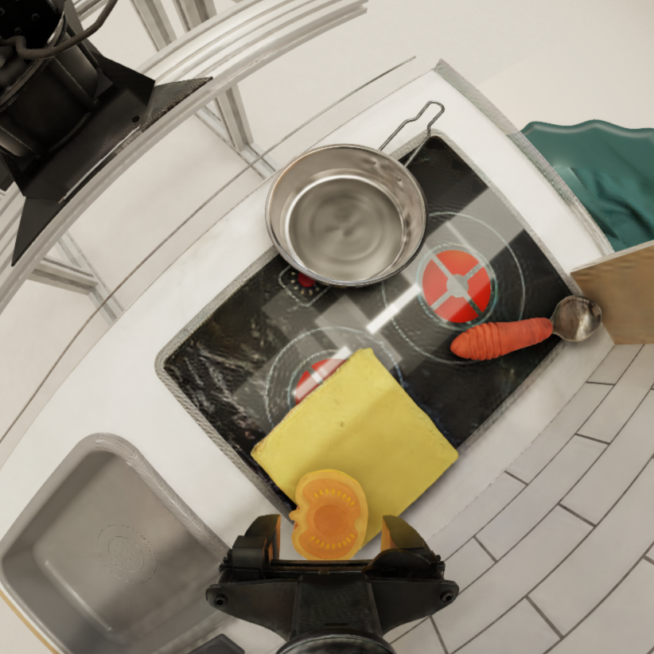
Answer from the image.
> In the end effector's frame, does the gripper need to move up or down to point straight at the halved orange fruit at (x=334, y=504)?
Up
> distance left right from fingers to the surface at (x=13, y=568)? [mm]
Left: 315 millimeters
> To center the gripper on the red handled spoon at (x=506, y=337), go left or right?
Right
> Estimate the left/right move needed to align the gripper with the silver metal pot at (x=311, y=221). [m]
Left: 0.011 meters
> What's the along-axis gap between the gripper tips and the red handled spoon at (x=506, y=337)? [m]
0.038 meters
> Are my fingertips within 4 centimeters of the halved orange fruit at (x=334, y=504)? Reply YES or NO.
YES
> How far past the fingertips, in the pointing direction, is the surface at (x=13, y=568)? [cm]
7.0 centimeters
